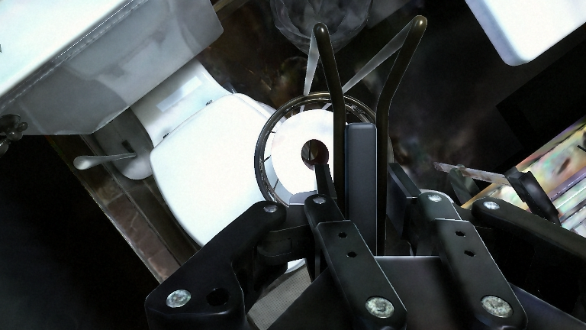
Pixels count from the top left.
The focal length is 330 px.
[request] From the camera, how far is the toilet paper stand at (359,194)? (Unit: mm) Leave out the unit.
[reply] 148
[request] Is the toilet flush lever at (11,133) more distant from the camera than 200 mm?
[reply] Yes
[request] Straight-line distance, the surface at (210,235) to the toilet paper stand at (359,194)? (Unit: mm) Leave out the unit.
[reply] 714
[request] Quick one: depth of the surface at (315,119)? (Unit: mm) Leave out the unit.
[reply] 485
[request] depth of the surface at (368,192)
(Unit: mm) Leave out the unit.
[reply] 148
